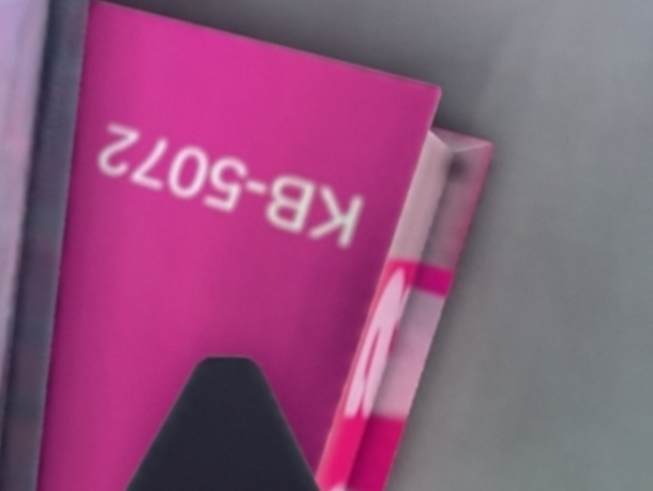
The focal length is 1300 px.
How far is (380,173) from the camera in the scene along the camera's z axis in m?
0.132

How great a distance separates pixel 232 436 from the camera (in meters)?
0.088

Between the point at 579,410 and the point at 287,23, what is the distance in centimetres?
6.2

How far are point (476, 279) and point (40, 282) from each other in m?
0.052

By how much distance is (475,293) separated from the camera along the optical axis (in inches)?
6.19

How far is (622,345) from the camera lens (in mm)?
151

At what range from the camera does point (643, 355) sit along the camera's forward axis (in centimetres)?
15.0

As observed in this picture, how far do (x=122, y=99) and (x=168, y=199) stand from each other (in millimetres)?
13

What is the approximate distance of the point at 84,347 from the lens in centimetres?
14.0

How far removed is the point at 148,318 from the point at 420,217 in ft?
0.115

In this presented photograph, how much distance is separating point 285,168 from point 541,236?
0.121ft

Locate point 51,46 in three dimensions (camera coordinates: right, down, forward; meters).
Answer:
(-0.031, -0.022, 0.145)

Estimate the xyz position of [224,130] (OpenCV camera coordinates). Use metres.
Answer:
(-0.011, -0.012, 0.138)

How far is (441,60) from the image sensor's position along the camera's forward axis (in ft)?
0.533

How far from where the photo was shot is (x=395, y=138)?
0.132m

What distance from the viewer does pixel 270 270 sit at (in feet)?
0.440

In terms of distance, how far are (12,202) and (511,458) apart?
0.065 m

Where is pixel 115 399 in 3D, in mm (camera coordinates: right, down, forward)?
(-23, 16, 138)
